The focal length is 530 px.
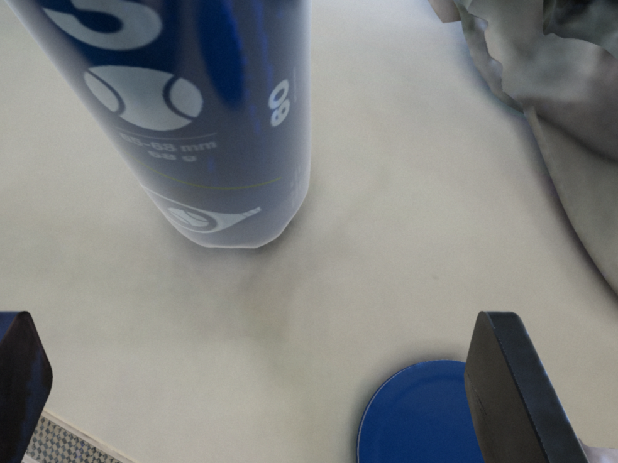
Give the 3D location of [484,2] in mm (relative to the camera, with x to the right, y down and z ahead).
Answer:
(86, -112, 258)

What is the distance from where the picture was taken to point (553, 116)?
0.866ft

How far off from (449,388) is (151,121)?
0.556 feet

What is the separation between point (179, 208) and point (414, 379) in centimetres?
12.4

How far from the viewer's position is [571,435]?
0.260 feet

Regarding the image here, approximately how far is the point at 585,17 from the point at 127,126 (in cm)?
26.5

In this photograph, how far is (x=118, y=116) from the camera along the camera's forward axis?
13.4cm

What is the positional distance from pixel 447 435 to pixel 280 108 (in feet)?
0.512

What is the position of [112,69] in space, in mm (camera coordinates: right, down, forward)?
(-42, -35, 112)

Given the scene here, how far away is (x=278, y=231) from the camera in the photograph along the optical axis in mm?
240

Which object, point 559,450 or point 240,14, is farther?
point 240,14

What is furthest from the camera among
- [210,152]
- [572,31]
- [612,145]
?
[572,31]

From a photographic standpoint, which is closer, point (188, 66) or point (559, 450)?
point (559, 450)

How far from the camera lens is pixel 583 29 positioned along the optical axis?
11.16 inches

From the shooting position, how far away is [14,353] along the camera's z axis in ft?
0.313

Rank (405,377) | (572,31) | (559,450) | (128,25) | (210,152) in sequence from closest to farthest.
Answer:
1. (559,450)
2. (128,25)
3. (210,152)
4. (405,377)
5. (572,31)

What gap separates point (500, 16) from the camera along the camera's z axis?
0.851 ft

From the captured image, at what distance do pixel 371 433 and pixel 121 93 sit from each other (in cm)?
17.1

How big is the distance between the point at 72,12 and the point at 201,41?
0.024 m

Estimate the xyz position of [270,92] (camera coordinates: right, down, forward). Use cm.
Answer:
(-1.0, -3.7, 13.8)

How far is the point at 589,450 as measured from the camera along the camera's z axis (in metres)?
0.081

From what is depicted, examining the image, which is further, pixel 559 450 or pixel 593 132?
pixel 593 132

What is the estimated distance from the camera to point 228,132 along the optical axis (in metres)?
0.143
